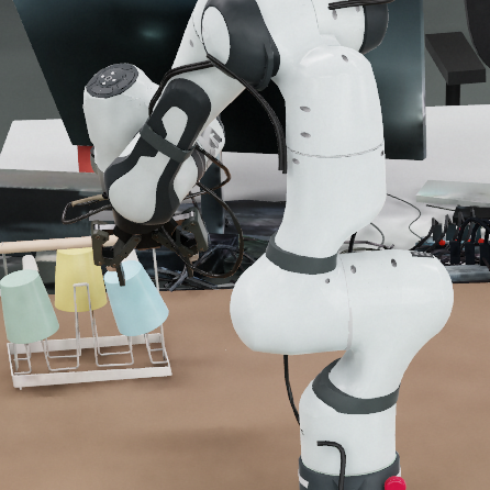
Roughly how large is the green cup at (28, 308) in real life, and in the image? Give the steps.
Real span ≈ 10.1 cm
Edge pixels: (22, 270), (34, 341)
Apparent span = √((34 - 22)² + (341 - 270)²) = 72 px
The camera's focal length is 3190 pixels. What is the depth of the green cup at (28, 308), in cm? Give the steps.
Depth = focal length · real span / apparent span = 3190 · 10.1 / 72 = 447.5 cm
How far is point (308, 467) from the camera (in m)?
3.72
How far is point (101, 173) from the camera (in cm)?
406.2
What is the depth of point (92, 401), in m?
4.37
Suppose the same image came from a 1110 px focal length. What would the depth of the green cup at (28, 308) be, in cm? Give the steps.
Depth = focal length · real span / apparent span = 1110 · 10.1 / 72 = 155.7 cm
